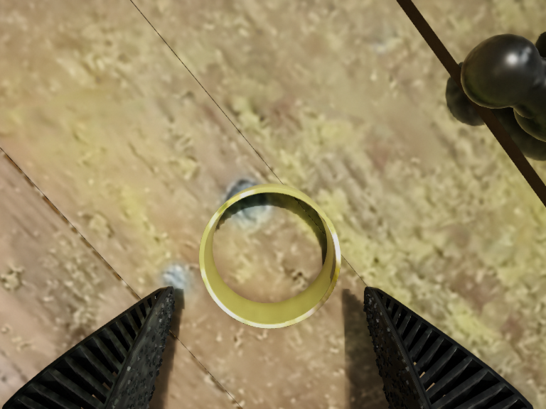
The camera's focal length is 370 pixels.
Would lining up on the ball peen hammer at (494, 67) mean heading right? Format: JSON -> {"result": true}
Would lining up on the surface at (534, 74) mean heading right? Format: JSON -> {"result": true}
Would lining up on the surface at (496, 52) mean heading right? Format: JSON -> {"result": true}
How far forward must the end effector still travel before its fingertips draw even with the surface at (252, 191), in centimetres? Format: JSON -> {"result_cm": 1.2}
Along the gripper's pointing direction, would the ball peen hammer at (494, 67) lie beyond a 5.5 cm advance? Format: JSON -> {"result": false}
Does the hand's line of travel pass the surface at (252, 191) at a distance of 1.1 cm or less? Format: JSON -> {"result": false}
